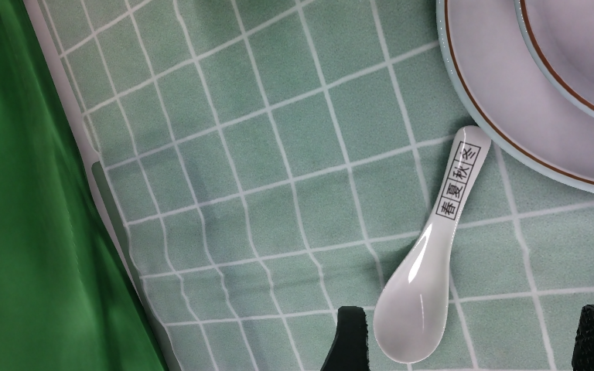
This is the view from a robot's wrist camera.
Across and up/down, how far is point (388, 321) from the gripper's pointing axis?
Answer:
0.2 cm left, then 6.0 cm down.
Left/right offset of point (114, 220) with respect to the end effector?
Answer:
21.2 cm left.
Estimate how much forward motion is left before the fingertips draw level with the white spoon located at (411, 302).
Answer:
About 10.1 cm.
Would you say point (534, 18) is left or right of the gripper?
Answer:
Right.
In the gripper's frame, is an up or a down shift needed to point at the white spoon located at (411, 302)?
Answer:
Down.
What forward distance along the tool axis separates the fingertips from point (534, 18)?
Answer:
About 5.5 cm.
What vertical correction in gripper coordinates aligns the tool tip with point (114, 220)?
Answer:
3.8 cm down.
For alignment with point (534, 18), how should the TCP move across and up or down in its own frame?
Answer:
3.5 cm right, then 9.4 cm up.
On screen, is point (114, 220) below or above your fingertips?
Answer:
Above.
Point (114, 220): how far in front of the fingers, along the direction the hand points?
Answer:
About 19.1 cm.
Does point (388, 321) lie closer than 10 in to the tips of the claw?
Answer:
Yes.
